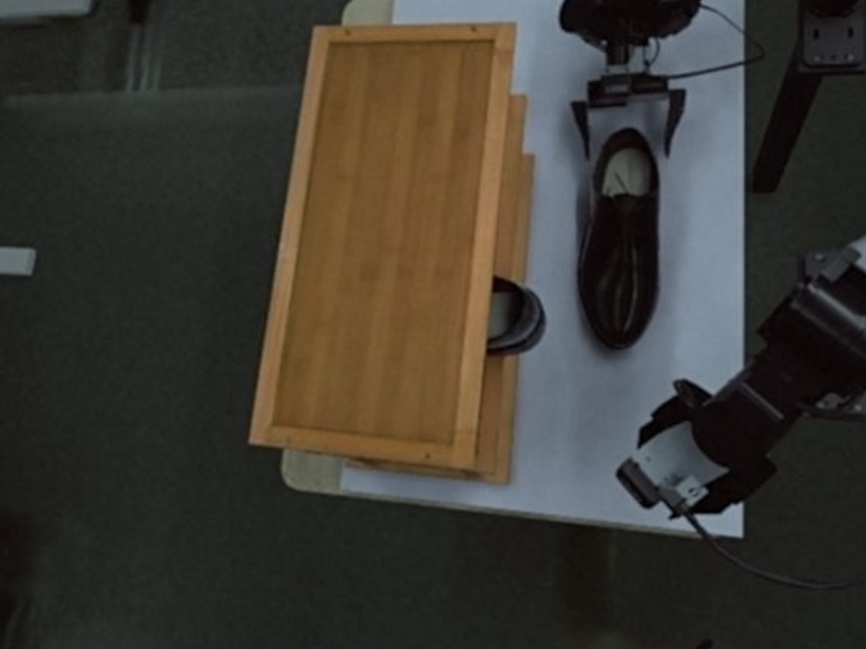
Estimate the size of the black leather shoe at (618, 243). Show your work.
Actual size ≈ 29.7 cm
Opposite edges: (617, 351), (620, 128)
Apparent size = √((620 − 617)² + (351 − 128)²) = 223 px
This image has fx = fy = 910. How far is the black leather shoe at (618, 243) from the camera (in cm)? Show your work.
Distance from the camera = focal length × actual size / apparent size = 910 × 29.7 / 223 = 121.2 cm
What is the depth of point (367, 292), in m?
0.915
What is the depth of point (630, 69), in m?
1.129
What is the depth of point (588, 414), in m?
1.183
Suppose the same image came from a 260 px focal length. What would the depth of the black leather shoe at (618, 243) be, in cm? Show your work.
Distance from the camera = focal length × actual size / apparent size = 260 × 29.7 / 223 = 34.6 cm
